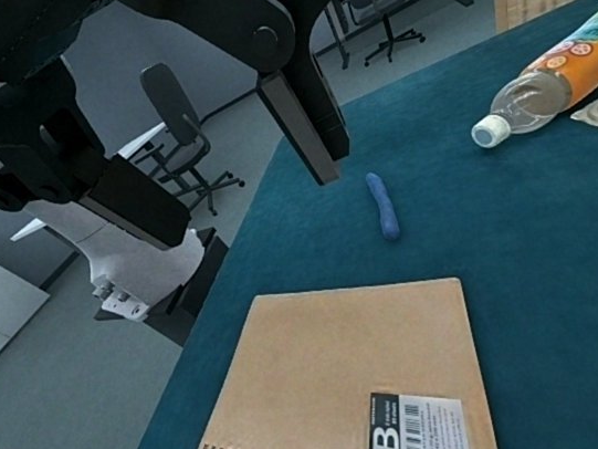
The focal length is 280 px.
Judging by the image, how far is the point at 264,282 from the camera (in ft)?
1.139

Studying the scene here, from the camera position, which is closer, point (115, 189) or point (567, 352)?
point (115, 189)

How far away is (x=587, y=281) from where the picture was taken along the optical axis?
19.8 cm

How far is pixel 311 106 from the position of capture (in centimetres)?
6.9

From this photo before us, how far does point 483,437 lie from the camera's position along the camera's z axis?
0.166 metres

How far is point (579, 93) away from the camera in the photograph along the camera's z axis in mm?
282

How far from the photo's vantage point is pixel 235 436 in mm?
227

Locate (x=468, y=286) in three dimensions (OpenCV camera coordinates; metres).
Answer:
(0.134, 0.049, 0.231)

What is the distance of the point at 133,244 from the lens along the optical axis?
1.244 ft

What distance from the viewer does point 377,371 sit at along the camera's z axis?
0.215m

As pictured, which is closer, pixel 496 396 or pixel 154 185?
pixel 154 185

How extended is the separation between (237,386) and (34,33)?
28.0cm

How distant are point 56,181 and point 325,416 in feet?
0.721

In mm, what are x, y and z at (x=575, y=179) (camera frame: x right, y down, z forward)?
(239, -40, 252)

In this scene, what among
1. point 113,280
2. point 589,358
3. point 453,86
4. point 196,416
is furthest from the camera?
point 453,86

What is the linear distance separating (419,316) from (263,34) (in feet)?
0.759

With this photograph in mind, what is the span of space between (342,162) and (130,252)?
0.352m
